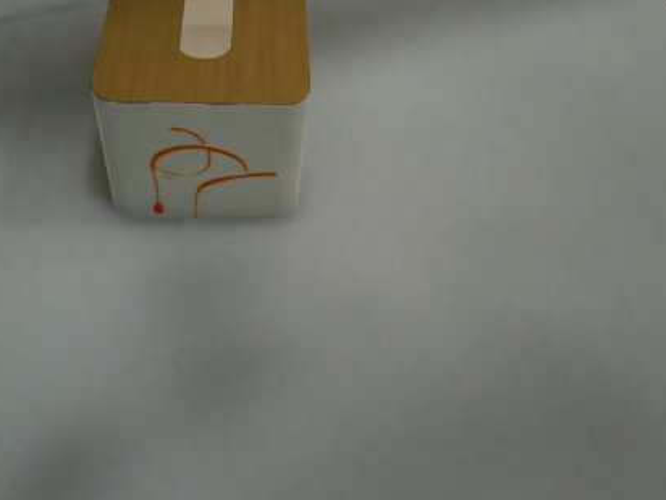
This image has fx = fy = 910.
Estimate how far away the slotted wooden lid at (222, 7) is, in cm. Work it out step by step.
True size ≈ 12.4 cm
Edge pixels: (108, 6), (306, 9)
Size in pixels = √((306 - 108)² + (9 - 6)²) = 198 px
Depth = focal length × true size / size in pixels = 910 × 12.4 / 198 = 57.0 cm
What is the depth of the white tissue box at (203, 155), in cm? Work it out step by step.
True size ≈ 11.7 cm
Edge pixels: (103, 155), (302, 155)
Size in pixels = 302 - 103 = 199 px
Depth = focal length × true size / size in pixels = 910 × 11.7 / 199 = 53.5 cm
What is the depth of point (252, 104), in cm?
50.7
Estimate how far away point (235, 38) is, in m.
0.55
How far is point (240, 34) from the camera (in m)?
0.55
